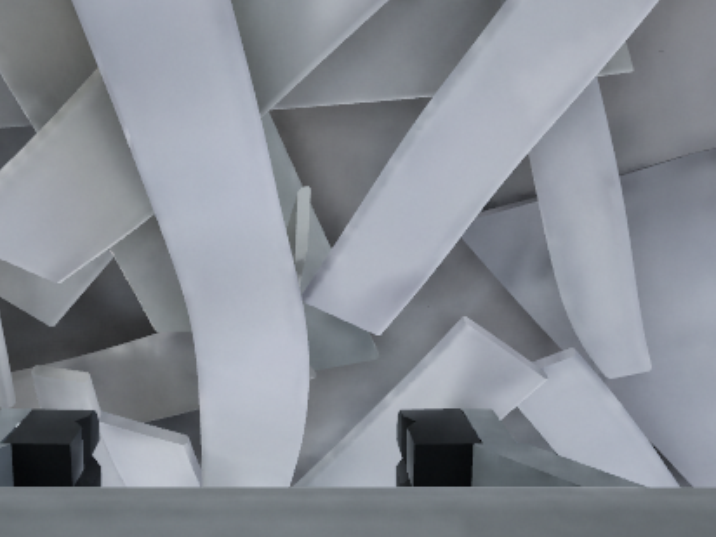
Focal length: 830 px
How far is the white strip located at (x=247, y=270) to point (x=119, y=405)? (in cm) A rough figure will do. 10 centimeters.
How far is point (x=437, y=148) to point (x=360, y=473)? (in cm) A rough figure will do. 12 centimeters.
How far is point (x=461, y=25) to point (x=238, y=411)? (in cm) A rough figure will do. 11 centimeters.
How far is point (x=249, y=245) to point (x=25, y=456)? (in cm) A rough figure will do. 9 centimeters.
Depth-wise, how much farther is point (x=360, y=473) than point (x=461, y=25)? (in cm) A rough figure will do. 7 centimeters.
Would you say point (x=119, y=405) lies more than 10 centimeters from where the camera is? Yes.
